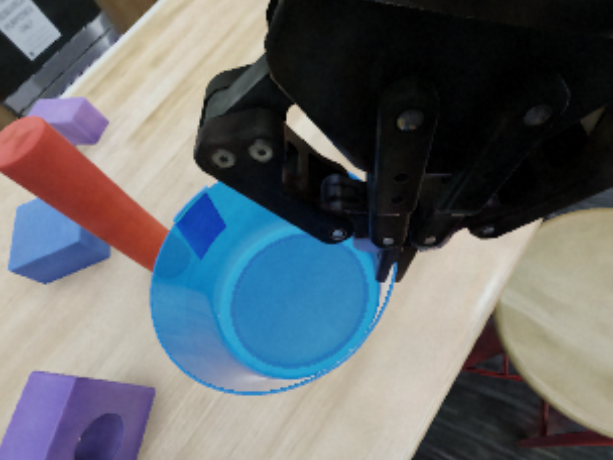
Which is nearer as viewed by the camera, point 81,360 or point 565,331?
point 81,360

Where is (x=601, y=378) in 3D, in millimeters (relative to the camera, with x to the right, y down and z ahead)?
(390, 197, 440)

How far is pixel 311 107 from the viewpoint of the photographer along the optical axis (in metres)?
0.080

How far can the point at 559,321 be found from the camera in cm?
48.5

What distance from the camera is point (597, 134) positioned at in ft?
0.299

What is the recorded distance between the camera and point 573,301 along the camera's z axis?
0.494 m

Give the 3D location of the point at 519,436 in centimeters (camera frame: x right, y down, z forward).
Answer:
(61.6, 59.9, 95.6)

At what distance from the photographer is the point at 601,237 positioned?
0.528 meters

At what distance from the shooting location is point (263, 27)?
0.465 meters

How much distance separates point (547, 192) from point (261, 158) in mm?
83

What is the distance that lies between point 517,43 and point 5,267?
0.483 m

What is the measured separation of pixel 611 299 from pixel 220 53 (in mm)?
627

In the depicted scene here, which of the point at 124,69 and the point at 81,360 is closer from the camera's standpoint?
the point at 81,360

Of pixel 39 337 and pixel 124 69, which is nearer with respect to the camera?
pixel 39 337

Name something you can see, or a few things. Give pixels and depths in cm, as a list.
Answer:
- red cylinder block [93,206]: 22.9 cm

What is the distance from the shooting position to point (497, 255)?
253 millimetres

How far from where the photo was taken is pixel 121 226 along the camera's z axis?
0.250 metres

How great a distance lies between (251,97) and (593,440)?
79.2 centimetres
